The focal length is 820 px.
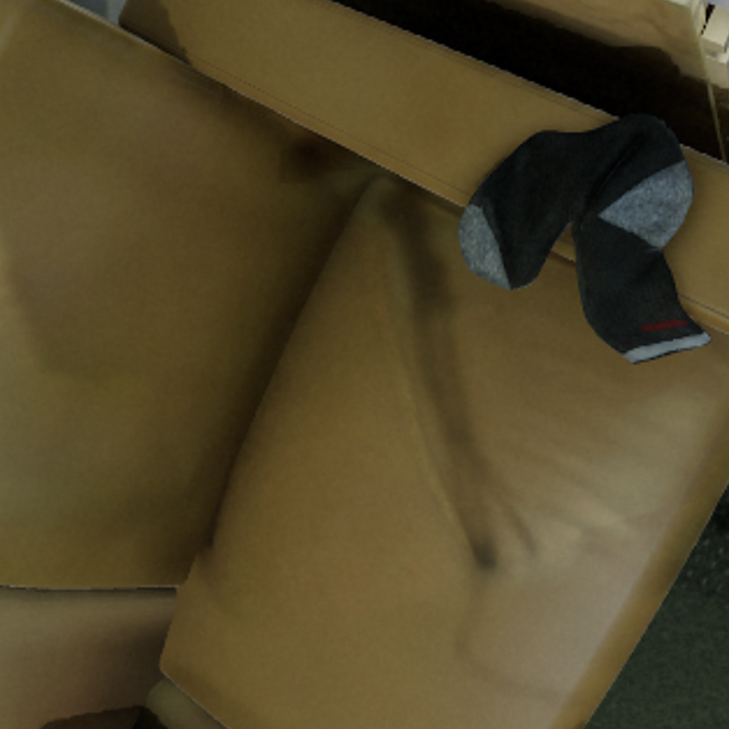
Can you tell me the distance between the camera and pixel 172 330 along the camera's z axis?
0.818 m

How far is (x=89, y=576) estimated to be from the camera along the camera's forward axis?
90.5cm

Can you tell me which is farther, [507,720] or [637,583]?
[507,720]

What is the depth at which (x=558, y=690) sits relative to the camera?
79.7 centimetres

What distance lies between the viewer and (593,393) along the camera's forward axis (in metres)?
0.764

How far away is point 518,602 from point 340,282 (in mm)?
383

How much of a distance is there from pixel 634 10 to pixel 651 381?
0.358 metres

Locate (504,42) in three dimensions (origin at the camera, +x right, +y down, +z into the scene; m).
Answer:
(0.151, -0.356, 0.853)

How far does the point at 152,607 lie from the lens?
0.995 metres

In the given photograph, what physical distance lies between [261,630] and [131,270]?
1.475 feet

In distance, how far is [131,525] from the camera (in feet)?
2.985

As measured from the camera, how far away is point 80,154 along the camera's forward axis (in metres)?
0.672

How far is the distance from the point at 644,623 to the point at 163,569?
55.0 cm

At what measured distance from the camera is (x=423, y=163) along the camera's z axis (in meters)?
0.592

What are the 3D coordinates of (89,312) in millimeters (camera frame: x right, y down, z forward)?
(-259, -38, 751)
